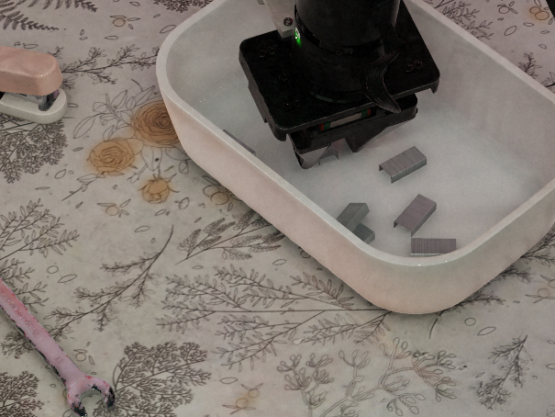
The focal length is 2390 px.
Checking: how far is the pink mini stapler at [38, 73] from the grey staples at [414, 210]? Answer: Approximately 24 centimetres
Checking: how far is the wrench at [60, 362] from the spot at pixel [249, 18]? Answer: Approximately 26 centimetres
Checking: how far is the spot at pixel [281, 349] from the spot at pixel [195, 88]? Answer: Approximately 20 centimetres
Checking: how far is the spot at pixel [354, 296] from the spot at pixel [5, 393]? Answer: Approximately 21 centimetres
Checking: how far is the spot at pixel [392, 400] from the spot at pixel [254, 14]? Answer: Approximately 28 centimetres
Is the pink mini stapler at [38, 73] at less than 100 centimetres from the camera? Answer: Nope
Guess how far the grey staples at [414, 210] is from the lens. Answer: Approximately 141 centimetres
